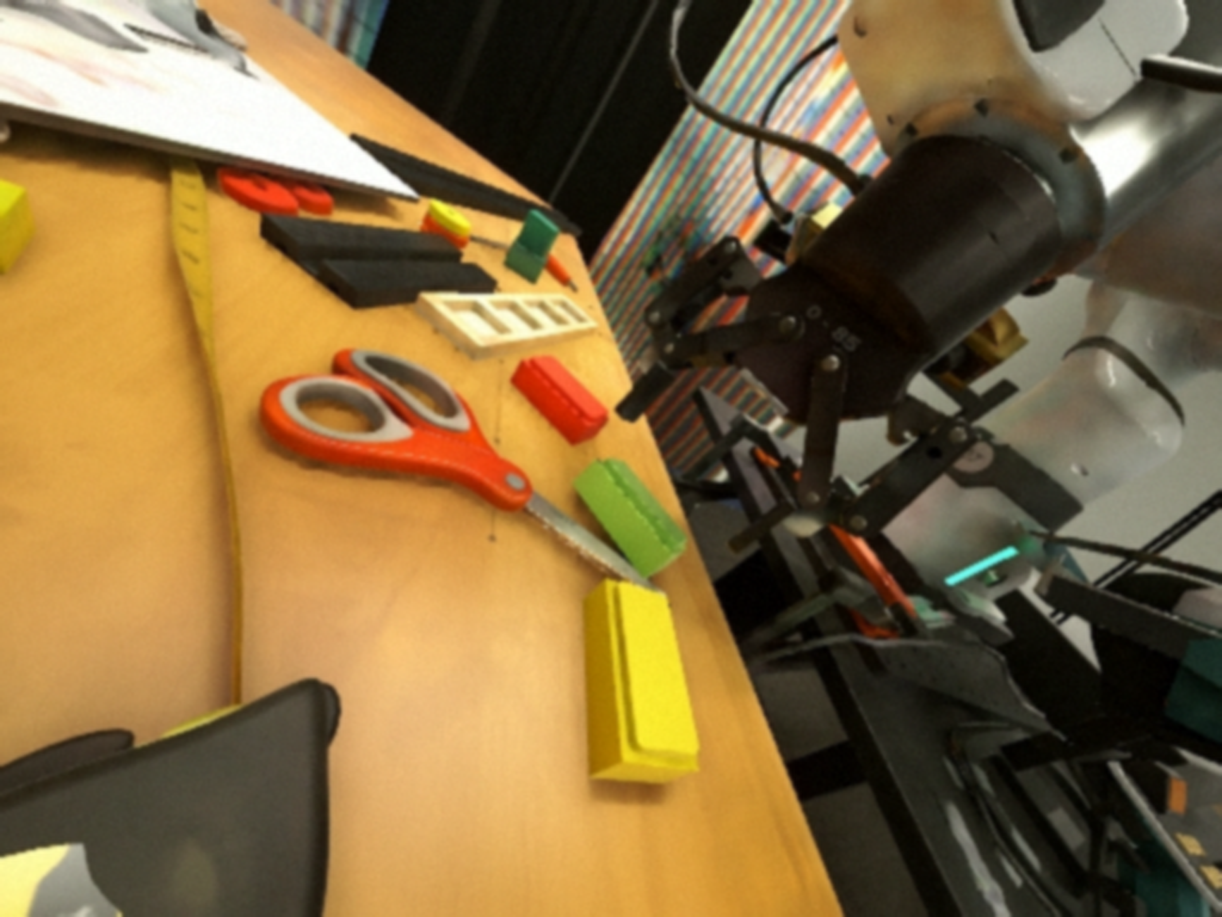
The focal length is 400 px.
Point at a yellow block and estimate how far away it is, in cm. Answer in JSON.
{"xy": [643, 741], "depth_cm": 12.1}
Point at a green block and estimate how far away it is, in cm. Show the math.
Pixel: (626, 497)
Endpoints: (589, 463), (669, 563)
Apparent size = √((669 − 589)² + (563 − 463)²) = 128 px
Actual size ≈ 6.5 cm
Depth = focal length × actual size ÷ apparent size = 400 × 6.5 ÷ 128 = 20.3 cm
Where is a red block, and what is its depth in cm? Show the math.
Pixel: (576, 423)
Endpoints: (522, 360), (596, 434)
Apparent size = √((596 − 522)² + (434 − 360)²) = 105 px
Actual size ≈ 6.8 cm
Depth = focal length × actual size ÷ apparent size = 400 × 6.8 ÷ 105 = 25.9 cm
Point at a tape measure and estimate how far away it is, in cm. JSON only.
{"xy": [120, 808], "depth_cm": 5.7}
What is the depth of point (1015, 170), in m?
0.129
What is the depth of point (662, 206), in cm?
126.1
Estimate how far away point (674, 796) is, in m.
0.140
